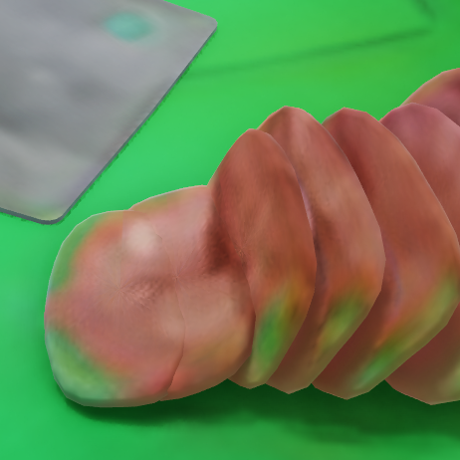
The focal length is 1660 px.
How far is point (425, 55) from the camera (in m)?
0.386
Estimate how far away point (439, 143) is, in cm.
31.3
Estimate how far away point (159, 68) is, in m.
0.367
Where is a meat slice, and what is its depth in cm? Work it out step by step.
Location: (127, 347)
Edges: (45, 308), (180, 308)
Span in the image = 180 - 45 = 135 px
True span ≈ 2.4 cm
Depth = focal length · true span / span in the image = 1660 · 2.4 / 135 = 29.5 cm
